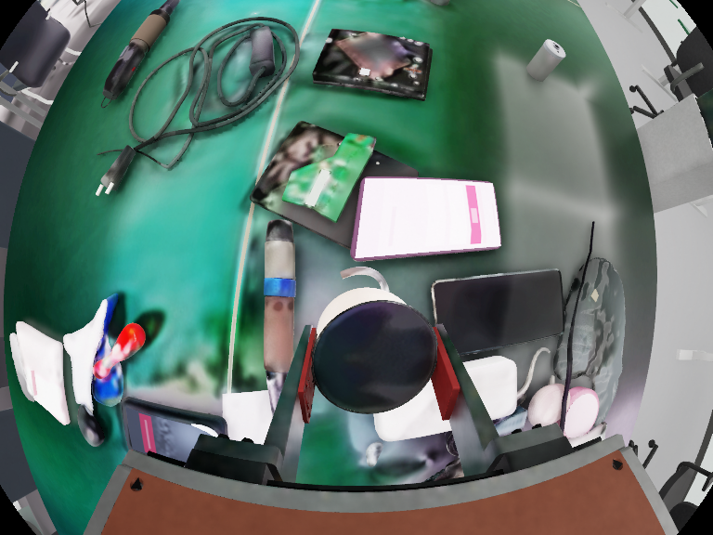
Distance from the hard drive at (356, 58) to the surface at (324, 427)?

roughly 0.43 metres

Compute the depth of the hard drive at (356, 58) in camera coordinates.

roughly 0.29 metres

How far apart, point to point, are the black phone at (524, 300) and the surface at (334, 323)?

roughly 0.25 metres

